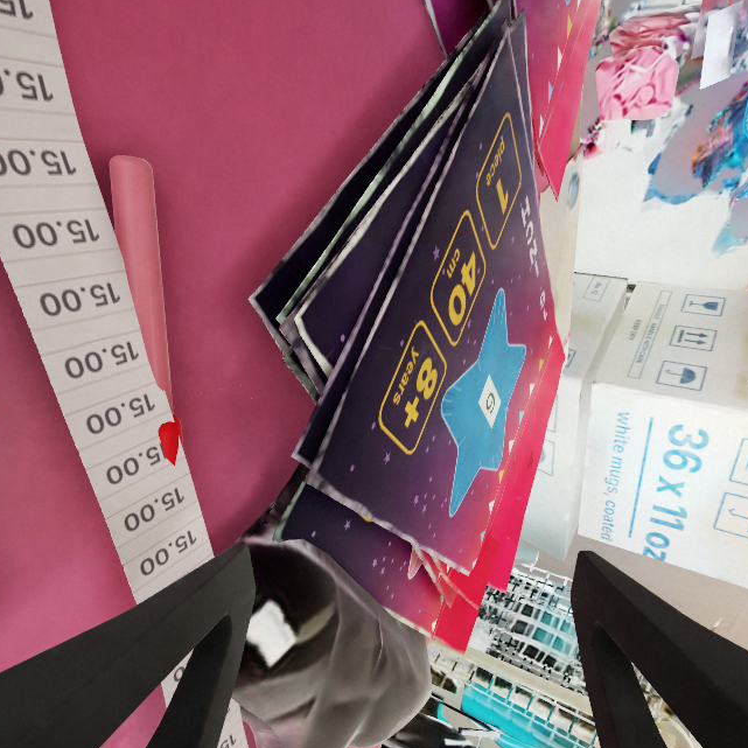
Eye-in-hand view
Relative to my gripper, is the balloon packet located at x=321, y=321 on the left or the right? -> left
Relative to my gripper, is the pink pen located at x=144, y=271 on the left or the right? -> left
Relative to my gripper, is the spot at x=552, y=161 on the left or the right? -> right
